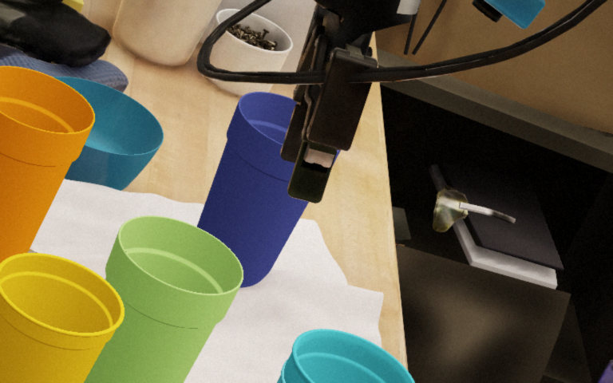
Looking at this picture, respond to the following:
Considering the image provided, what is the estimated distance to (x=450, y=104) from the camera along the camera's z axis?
2.837 meters

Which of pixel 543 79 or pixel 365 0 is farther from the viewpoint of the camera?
pixel 543 79

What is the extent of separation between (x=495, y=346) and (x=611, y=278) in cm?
32.1

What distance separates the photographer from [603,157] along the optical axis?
287.5 centimetres

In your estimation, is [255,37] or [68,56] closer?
[68,56]

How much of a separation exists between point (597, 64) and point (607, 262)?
454 millimetres

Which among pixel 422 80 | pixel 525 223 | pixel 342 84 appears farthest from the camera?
pixel 525 223

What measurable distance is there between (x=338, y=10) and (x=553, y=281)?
5.747ft

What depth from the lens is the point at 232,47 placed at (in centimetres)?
192.1

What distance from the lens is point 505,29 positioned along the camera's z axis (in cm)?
284.9

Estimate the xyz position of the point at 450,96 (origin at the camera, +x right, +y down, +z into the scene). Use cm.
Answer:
(20.3, -13.3, 283.2)

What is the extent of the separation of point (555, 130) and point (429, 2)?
25.7 cm

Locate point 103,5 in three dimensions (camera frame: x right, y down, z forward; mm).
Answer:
(-202, -186, 2002)

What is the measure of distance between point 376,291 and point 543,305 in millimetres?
1272

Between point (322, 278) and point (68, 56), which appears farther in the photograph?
point (68, 56)

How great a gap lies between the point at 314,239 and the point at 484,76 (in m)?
1.185

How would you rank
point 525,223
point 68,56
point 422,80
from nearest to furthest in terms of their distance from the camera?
point 68,56 < point 422,80 < point 525,223

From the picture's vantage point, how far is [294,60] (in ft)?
6.644

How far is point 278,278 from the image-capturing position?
1.623m

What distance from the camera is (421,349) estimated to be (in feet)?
9.633

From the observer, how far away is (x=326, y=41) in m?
1.248

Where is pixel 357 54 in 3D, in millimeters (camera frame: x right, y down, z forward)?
(31, -82, 1204)

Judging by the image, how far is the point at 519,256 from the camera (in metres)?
2.897
